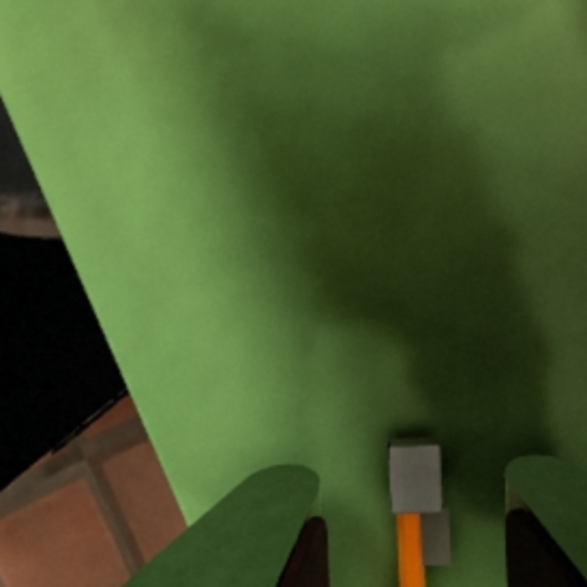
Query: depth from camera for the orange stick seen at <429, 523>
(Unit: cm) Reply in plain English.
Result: I'd say 13 cm.
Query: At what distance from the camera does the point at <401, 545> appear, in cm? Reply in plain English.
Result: Roughly 13 cm from the viewpoint.
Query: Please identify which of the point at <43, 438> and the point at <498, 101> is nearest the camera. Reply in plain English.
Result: Pretty sure it's the point at <498, 101>.
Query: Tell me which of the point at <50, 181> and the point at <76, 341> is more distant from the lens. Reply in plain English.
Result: I think the point at <76, 341>.
